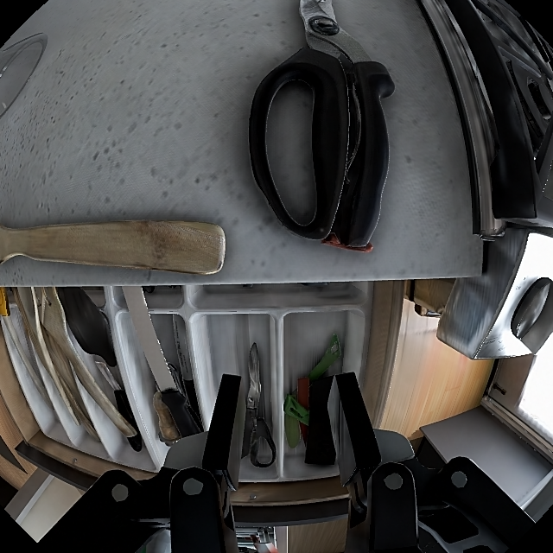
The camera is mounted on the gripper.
Operator: You're looking through the wrist camera. How would you move to aim straight at the scissors seen at (254,395)? Answer in a sentence.
Robot: Adjust 32 mm left and 180 mm down.
Operator: the move, not forward, that aims the claw at the black kitchen scissors seen at (324,43)? Reply in plain English.
Robot: 24 mm right and 159 mm up to line up with the black kitchen scissors seen at (324,43).
Operator: How far in the gripper's pointing direction does the black kitchen scissors seen at (324,43) lie beyond the fingertips? Tell me briefly.
Robot: 78 mm ahead.
Operator: How far apart are the fingertips and the knife seen at (142,318)? Tell me briefly.
Robot: 208 mm away.
Operator: Figure out whether the wooden turner seen at (49,316) lies left or right of the hand. Tell me briefly.
Robot: The wooden turner seen at (49,316)? left.
Operator: How far forward, along the gripper's axis, is the wooden turner seen at (49,316) from the tips of the jaws? Tell me briefly.
Robot: 116 mm in the pointing direction.
Operator: What's the horizontal offset of the spot at (331,509) from the tool tip in this view? Answer in a sentence.
Robot: I'd say 74 mm right.
Operator: how far ahead of the gripper tips is the spot at (64,225) along its axis
Tell me briefly.
Robot: The spot at (64,225): 44 mm.
